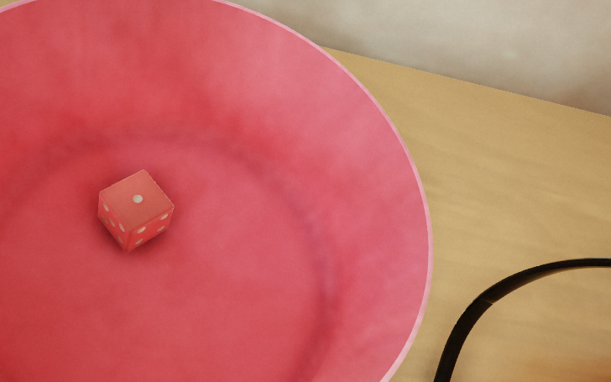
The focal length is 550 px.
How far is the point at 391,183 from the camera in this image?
0.152 metres

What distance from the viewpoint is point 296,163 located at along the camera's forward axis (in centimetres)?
17.8

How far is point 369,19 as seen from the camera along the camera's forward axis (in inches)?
10.42

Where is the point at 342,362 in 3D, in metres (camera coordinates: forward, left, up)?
(0.139, -0.009, -0.043)

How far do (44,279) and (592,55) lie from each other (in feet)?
0.909

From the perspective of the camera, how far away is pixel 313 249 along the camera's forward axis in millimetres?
176

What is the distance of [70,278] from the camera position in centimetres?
14.7

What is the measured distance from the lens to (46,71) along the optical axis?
144 millimetres

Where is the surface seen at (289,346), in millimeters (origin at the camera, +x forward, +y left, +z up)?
(158, 4, -45)

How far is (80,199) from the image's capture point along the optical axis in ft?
0.522

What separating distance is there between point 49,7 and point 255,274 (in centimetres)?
9.0

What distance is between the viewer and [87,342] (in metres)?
0.141

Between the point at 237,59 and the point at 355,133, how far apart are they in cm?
4.1

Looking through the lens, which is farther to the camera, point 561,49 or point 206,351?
point 561,49

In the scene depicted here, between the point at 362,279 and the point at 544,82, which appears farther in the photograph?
the point at 544,82

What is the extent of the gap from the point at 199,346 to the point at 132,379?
19 mm
